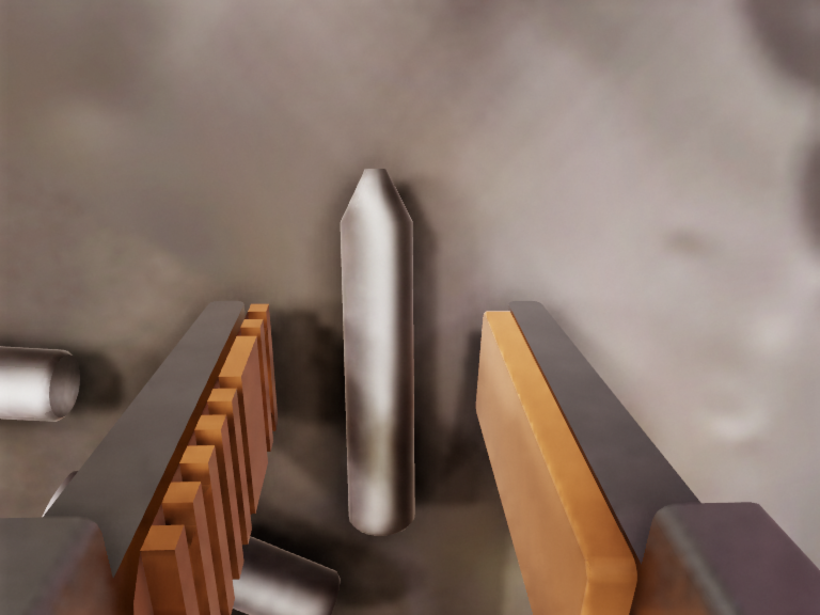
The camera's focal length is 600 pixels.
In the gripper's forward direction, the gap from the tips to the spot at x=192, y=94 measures 12 millimeters.
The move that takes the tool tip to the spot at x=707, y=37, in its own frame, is 41 millimeters to the right, 36 millimeters up and 14 millimeters forward.
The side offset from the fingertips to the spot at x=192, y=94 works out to 21 millimeters to the left.
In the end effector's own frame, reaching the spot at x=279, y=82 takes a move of 11 millimeters to the left, 31 millimeters up and 12 millimeters forward.
